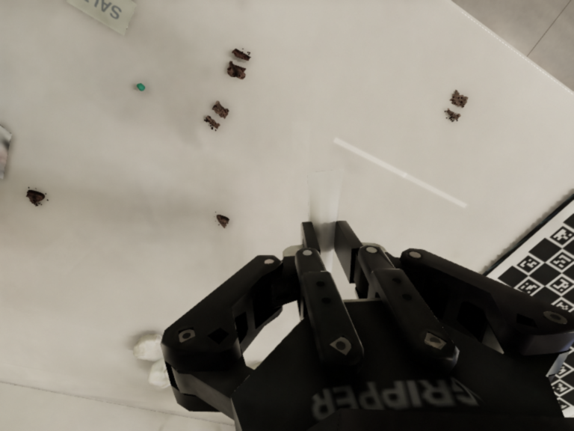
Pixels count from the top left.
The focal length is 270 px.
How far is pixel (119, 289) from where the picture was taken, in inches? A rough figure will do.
approximately 12in

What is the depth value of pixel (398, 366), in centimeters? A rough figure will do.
approximately 7cm

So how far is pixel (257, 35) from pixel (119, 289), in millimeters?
approximately 284mm

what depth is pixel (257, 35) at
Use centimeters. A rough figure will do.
approximately 19cm

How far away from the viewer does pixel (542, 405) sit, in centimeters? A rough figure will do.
approximately 6cm

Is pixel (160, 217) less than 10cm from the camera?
no

